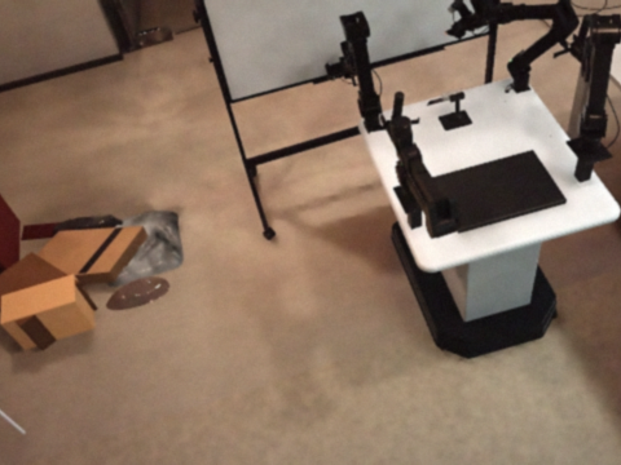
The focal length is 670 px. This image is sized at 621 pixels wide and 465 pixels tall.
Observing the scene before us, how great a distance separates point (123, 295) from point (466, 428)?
162.8 centimetres

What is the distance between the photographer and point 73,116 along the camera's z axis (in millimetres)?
4088

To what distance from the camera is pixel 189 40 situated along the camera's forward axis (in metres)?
4.439

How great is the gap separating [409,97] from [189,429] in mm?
2158

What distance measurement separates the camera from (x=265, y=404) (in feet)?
8.868

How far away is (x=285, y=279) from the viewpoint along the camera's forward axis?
308.6 cm

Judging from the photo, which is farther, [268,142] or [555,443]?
[268,142]

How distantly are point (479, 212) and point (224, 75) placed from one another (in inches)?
48.41

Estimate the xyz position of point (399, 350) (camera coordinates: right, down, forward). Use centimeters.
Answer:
(36.7, 49.1, 276.9)

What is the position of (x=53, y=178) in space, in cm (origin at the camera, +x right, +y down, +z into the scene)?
(-141.3, -29.6, 375.5)

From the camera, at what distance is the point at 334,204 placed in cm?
333.6

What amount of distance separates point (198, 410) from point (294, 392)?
394 millimetres

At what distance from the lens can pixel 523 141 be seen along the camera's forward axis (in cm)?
241.5

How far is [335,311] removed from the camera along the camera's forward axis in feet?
9.627

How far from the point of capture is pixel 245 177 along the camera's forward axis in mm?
3548

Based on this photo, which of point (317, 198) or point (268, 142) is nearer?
point (317, 198)
